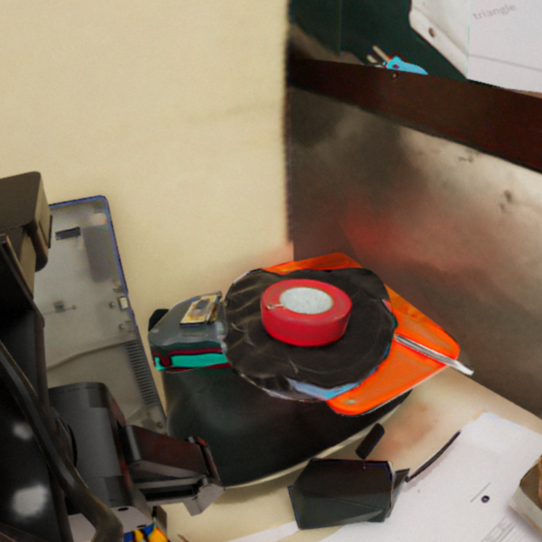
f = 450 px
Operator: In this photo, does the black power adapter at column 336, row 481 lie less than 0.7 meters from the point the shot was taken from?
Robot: yes
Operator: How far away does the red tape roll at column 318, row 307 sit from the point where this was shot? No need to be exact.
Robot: approximately 0.36 meters
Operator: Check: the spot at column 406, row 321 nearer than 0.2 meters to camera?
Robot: no
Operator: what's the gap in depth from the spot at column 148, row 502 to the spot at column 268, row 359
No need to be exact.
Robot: approximately 0.12 meters
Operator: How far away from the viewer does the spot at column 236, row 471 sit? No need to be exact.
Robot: approximately 0.30 meters
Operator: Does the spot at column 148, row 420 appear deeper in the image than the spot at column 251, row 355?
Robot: yes
